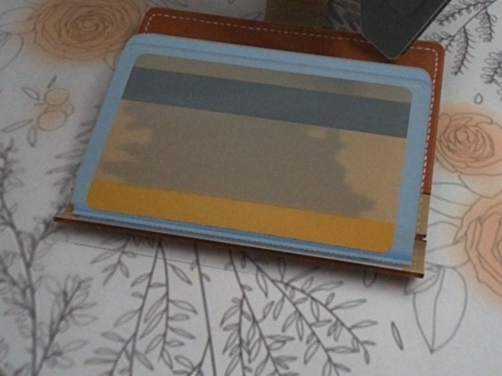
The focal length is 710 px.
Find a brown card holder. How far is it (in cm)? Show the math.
Location: (321, 142)
Opposite edges: (113, 73), (437, 123)
Apparent size = sqrt((437 - 113)**2 + (123 - 73)**2) = 328 px
Real size ~ 9.9 cm
Depth = focal length * real size / apparent size = 710 * 9.9 / 328 = 21.4 cm
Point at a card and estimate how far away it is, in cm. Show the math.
Location: (247, 214)
Opposite edges: (88, 192), (393, 239)
Apparent size = sqrt((393 - 88)**2 + (239 - 192)**2) = 309 px
Real size ~ 8.5 cm
Depth = focal length * real size / apparent size = 710 * 8.5 / 309 = 19.5 cm
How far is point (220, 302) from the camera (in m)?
0.190
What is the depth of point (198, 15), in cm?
24.6
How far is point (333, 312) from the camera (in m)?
0.188
